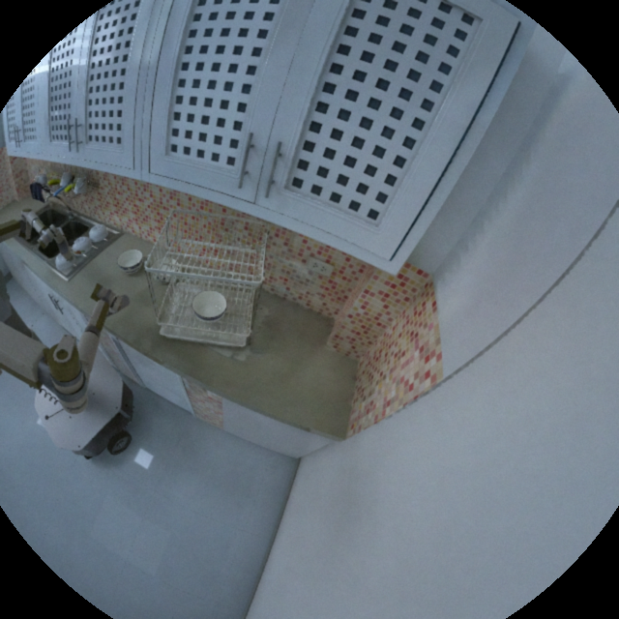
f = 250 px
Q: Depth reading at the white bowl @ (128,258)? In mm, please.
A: Maybe 1133mm.
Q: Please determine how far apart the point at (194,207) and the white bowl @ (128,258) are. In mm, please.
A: About 507mm.
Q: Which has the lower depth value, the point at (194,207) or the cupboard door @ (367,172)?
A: The cupboard door @ (367,172).
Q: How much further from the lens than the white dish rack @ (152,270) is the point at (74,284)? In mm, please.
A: 261mm.
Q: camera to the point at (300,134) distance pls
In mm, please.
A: About 484mm from the camera.
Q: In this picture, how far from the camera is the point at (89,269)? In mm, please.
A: 1026mm, roughly.
